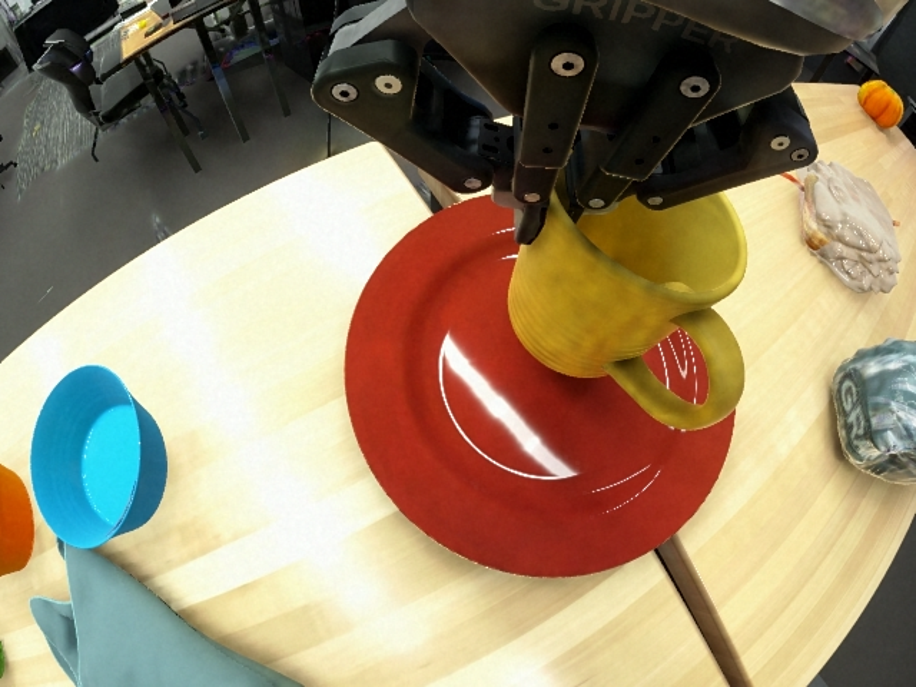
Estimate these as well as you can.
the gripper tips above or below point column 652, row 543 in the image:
above
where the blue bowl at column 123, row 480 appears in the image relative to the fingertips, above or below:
below
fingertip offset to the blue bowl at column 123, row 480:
left 27 cm, then down 14 cm, then forward 7 cm
